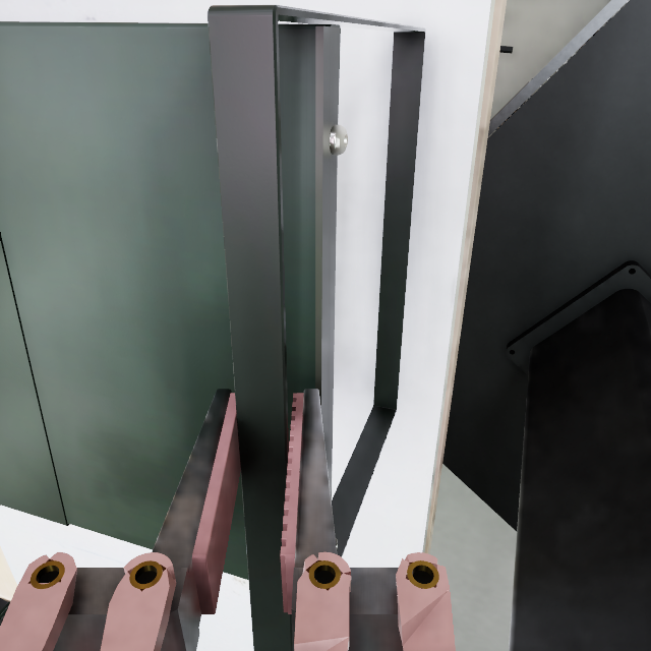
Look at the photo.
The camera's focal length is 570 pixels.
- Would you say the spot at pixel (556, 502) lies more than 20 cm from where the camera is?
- yep
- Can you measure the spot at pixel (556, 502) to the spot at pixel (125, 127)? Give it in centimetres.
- 40.6 cm
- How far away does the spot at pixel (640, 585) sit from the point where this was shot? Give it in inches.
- 12.9 in
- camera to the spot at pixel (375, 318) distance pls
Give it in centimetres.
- 36.3 cm
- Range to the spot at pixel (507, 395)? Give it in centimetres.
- 73.3 cm
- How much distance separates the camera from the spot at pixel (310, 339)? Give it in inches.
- 7.1 in
